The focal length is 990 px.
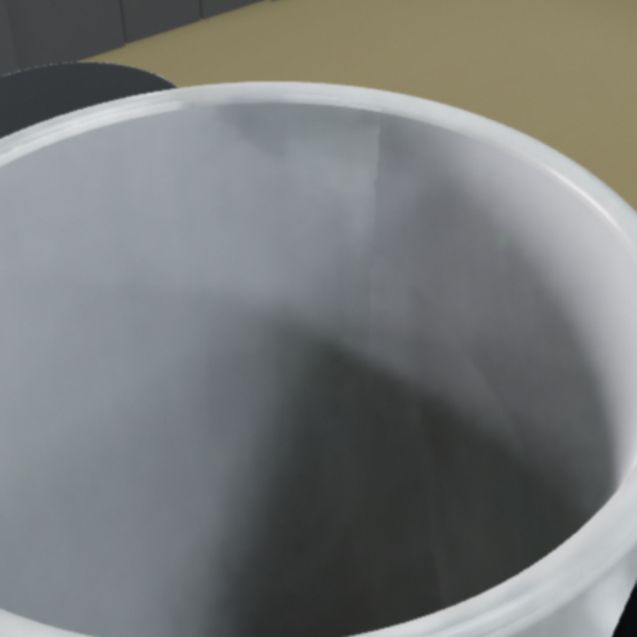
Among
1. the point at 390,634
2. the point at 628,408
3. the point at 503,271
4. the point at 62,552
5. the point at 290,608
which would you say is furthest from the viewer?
the point at 290,608

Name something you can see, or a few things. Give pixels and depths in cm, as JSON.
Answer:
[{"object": "white mug", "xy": [353, 532], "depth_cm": 17.1}]

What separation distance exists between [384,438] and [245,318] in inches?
1.18

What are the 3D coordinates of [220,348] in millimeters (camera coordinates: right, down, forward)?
(-15, 5, 149)

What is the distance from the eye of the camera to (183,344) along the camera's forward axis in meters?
0.146

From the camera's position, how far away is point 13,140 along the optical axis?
4.59 inches

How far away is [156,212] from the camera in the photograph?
0.132 meters

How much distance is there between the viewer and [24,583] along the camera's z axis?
5.39 inches

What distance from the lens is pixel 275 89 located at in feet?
0.414

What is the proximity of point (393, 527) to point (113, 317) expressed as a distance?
61mm

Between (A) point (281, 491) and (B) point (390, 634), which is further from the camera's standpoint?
(A) point (281, 491)

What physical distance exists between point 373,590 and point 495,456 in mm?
51

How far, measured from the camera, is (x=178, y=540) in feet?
0.552

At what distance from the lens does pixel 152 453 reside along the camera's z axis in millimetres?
155

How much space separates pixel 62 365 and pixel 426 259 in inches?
2.02

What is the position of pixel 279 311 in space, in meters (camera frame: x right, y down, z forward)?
(-0.006, -0.001, 0.146)

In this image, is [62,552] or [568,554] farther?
[62,552]

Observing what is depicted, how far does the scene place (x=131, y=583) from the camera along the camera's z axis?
0.541 ft
